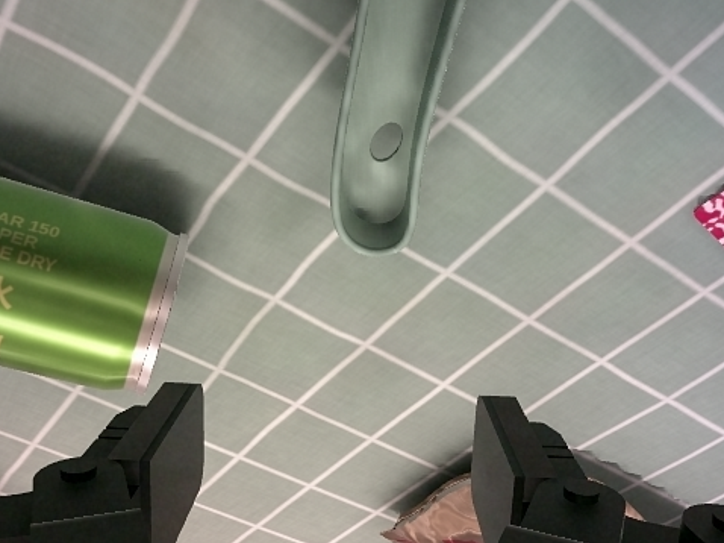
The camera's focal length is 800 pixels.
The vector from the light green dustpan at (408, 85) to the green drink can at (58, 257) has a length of 4.2 inches.
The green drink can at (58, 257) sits 8.6 inches from the camera.
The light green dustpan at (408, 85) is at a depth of 7.6 inches.
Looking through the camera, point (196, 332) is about 11.7 inches away.
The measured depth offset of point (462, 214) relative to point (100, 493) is 5.9 inches.
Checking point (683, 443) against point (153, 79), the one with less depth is point (153, 79).
